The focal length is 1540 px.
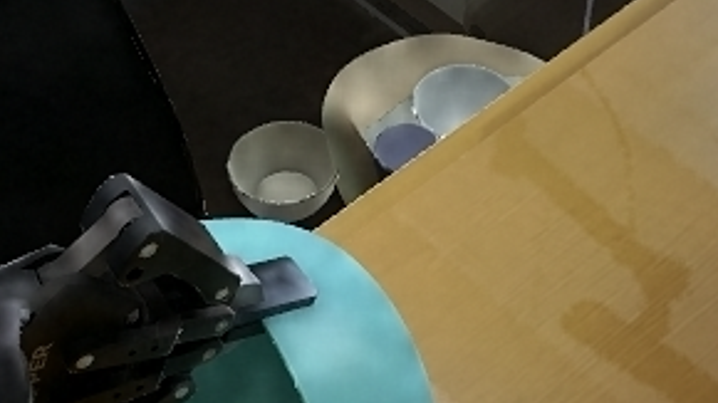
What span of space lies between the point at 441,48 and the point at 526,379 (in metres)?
1.03

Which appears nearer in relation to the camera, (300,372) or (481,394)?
(300,372)

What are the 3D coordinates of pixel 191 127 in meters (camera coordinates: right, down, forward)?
(-0.212, -0.094, 1.949)

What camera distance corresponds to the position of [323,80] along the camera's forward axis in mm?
1999

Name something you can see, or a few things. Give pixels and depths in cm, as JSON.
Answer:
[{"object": "bowl", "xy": [276, 156], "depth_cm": 189.3}]

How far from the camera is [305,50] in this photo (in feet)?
6.67

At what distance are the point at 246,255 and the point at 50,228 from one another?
30.9cm

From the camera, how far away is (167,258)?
0.47 m

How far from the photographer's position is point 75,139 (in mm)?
824

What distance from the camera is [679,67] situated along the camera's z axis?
0.91m

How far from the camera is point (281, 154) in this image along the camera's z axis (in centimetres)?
189.2

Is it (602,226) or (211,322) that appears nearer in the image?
(211,322)

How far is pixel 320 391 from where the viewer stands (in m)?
0.54

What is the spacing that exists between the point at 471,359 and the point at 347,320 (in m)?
0.23

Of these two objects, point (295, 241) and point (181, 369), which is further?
point (295, 241)

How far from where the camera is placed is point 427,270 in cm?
81.4

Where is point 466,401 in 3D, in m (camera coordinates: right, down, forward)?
(0.053, 0.099, 0.763)

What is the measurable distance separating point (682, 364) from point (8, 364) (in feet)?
1.39
